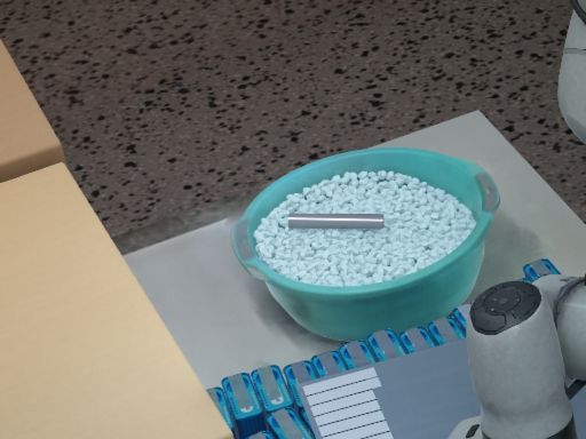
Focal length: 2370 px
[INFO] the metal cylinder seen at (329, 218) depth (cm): 294
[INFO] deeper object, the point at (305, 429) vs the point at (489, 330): point at (305, 429)
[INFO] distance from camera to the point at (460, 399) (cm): 262
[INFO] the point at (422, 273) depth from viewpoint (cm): 279
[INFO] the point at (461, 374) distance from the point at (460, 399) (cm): 4
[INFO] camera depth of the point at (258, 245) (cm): 291
